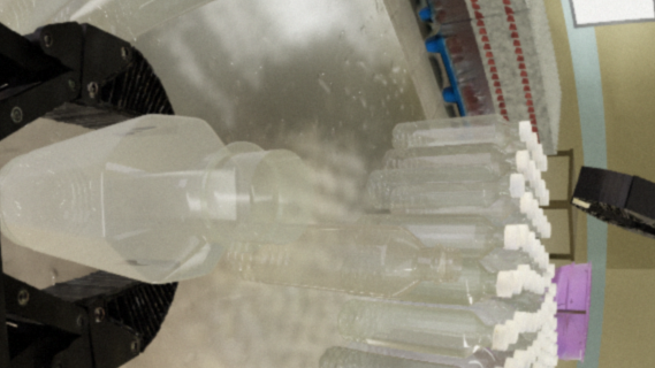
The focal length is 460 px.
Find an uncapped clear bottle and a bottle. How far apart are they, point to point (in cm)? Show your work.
Uncapped clear bottle: pixel (320, 255), depth ≈ 35.9 cm
Bottle: pixel (151, 231), depth ≈ 12.5 cm
Gap in the image plane ≈ 6.3 cm
Depth gap = 35.9 − 12.5 = 23.4 cm
Total distance = √(gap in the image plane² + depth gap²) = √(6.3² + 23.4²) = 24.2 cm
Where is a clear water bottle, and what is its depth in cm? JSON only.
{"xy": [458, 193], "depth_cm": 56.6}
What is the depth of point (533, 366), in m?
0.77
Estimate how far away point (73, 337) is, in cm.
11.5
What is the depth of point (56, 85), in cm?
10.8
